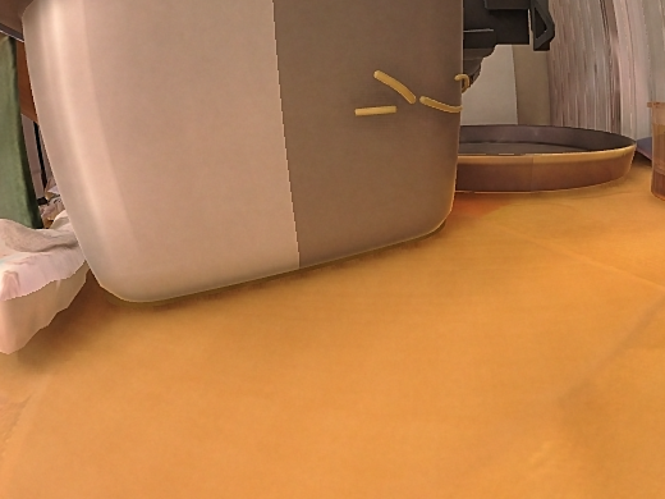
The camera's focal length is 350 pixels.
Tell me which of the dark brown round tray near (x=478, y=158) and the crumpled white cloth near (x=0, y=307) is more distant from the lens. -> The farther one is the dark brown round tray.
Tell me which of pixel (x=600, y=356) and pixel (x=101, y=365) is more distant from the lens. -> The farther one is pixel (x=101, y=365).
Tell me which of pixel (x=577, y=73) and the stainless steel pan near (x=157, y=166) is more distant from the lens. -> The farther one is pixel (x=577, y=73).
